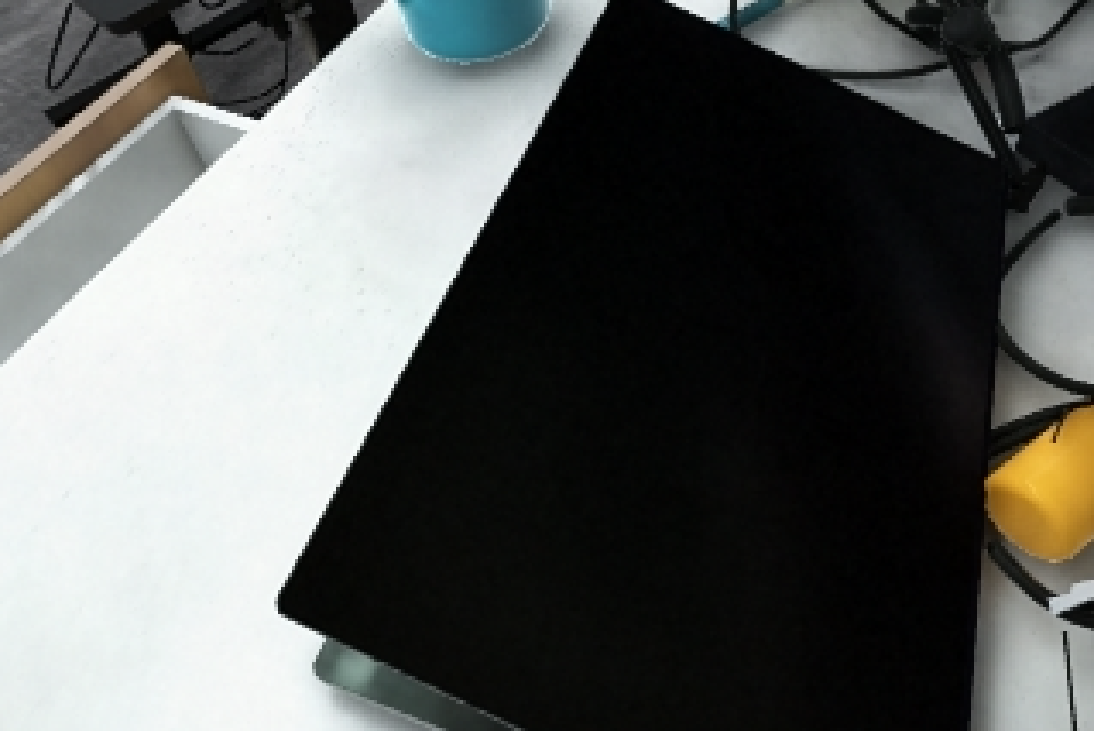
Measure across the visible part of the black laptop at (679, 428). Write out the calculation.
Real size: about 23.5 cm
Endpoints: (433, 312), (980, 571)
Size in the image = sqrt((980 - 433)^2 + (571 - 312)^2) = 605 px
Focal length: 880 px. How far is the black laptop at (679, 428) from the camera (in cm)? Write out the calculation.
Depth = focal length * real size / size in the image = 880 * 23.5 / 605 = 34.2 cm
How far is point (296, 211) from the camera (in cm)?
54.7
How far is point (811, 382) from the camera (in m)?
0.37
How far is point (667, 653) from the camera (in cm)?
29.4
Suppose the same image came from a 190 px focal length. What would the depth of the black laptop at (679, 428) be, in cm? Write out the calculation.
Depth = focal length * real size / size in the image = 190 * 23.5 / 605 = 7.4 cm
